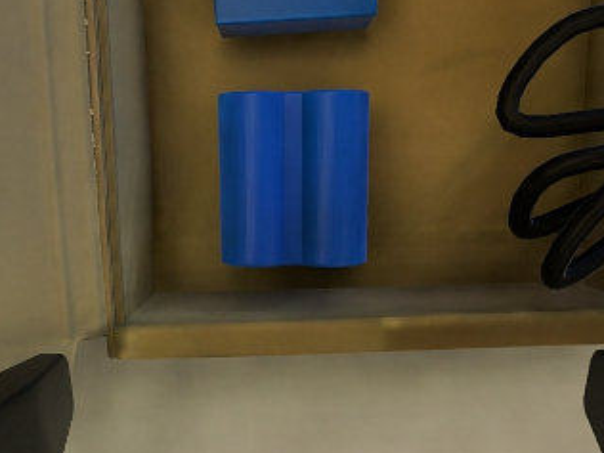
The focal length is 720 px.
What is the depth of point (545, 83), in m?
0.186
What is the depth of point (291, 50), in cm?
18.6
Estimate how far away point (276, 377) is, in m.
0.207
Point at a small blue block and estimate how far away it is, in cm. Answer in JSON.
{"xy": [301, 169], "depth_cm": 16.1}
